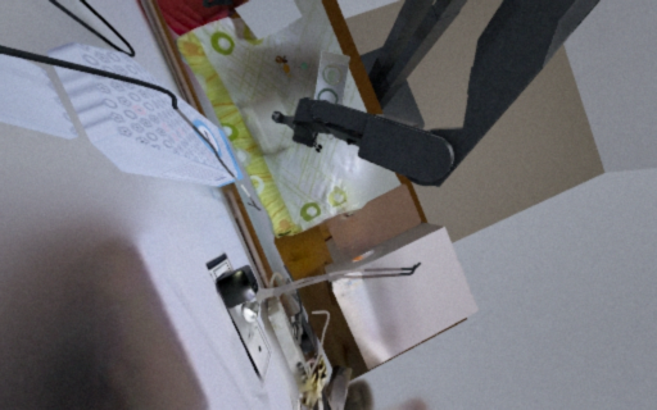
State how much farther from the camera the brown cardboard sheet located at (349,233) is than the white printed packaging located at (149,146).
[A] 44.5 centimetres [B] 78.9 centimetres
A
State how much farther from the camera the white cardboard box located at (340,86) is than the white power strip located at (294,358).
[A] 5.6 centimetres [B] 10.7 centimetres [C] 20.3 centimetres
C
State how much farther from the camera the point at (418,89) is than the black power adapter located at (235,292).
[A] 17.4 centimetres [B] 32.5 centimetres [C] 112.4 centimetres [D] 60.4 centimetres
C
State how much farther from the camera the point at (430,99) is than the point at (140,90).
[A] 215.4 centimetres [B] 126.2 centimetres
B
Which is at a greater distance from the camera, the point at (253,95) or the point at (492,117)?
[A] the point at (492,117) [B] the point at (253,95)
B
